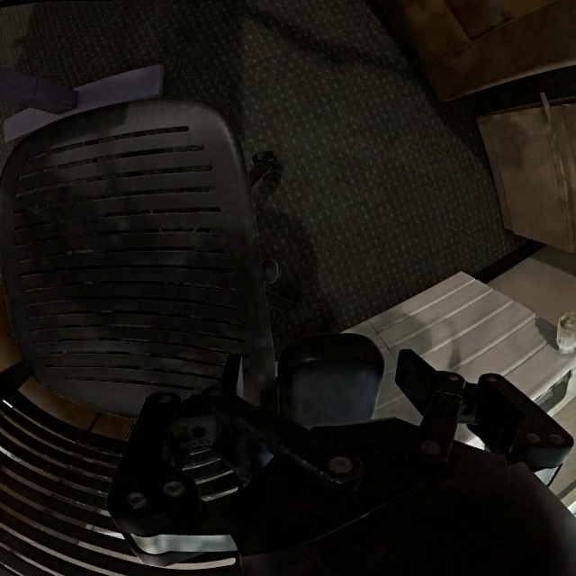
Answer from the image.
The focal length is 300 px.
The distance from the black chair at (347, 363) to the point at (339, 518) is 8.7 cm.
The distance from the camera to the point at (35, 202) is 31.3 cm.
In the real scene, the point at (504, 375) and the point at (391, 346) are separated by 26.4 cm, point to point.
Ranking the point at (240, 416) and the black chair at (347, 363) by depth, the farther comes out as the black chair at (347, 363).
The point at (391, 346) and the point at (339, 518) differ in depth, and the closer of them is the point at (339, 518).
Judging by eye, the point at (481, 238) is 85.9 cm from the camera.
Judging by eye, the point at (504, 375) is 39.8 cm from the camera.
The point at (546, 87) has a depth from the camera of 66.1 cm.
